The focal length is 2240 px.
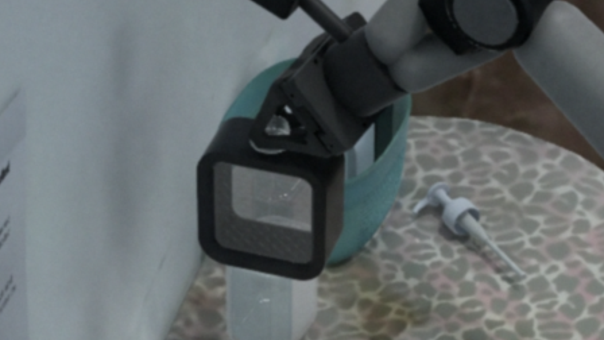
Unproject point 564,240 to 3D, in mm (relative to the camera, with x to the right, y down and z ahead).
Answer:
(240, 65, 2045)

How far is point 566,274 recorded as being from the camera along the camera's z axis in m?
2.005

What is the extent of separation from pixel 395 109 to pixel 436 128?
0.101 m

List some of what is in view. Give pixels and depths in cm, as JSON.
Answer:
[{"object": "black square dispenser", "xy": [285, 232], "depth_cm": 167.7}]

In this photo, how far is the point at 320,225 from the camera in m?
1.656

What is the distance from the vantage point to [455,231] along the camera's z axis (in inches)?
80.28

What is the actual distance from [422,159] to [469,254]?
0.495 feet

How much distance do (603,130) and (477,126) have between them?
72.2cm

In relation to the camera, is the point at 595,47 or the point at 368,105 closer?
the point at 595,47

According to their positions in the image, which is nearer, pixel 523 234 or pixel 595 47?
pixel 595 47

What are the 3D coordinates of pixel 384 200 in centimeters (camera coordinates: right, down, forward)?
(7.5, 2.8, 203.3)

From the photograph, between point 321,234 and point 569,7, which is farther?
point 321,234

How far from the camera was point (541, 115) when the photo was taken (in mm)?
3306

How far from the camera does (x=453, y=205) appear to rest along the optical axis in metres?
2.037

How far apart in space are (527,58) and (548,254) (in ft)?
1.901

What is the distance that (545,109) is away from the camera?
331.7 centimetres

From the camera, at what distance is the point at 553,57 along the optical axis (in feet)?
4.806

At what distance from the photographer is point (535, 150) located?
85.03 inches
